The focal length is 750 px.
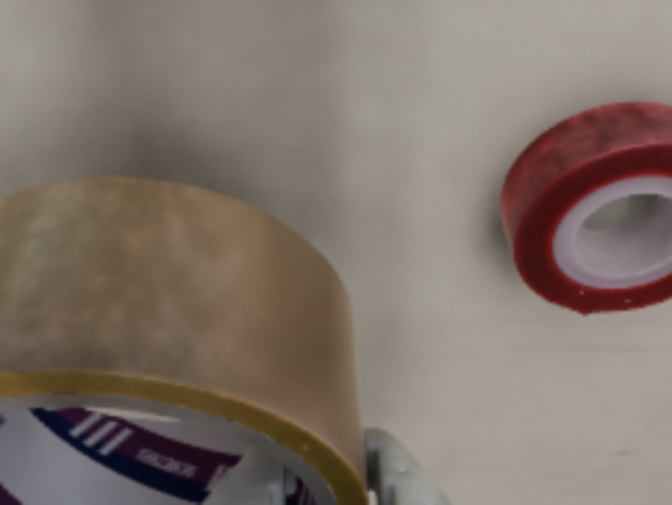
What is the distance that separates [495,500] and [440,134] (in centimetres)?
18.1

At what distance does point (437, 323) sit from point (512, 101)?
81mm

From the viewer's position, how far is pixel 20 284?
0.118 m

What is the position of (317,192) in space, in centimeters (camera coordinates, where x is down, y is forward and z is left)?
(-1.6, 19.9, 0.5)

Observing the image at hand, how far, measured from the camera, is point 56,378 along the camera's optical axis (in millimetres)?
107

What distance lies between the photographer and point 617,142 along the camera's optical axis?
172 millimetres

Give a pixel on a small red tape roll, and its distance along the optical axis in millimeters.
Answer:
[651,140], 171 millimeters

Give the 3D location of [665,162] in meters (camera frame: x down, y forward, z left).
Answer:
(-0.021, 0.174, -0.074)

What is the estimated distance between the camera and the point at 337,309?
15.0 centimetres

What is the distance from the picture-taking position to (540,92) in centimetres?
18.0

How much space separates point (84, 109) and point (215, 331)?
0.289 feet

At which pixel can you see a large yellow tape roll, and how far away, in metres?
[6, 328], 0.112 metres

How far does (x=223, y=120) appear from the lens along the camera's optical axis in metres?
0.183

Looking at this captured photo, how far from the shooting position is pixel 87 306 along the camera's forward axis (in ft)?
0.376

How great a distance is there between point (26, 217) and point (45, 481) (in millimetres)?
76

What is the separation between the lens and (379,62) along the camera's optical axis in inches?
6.81
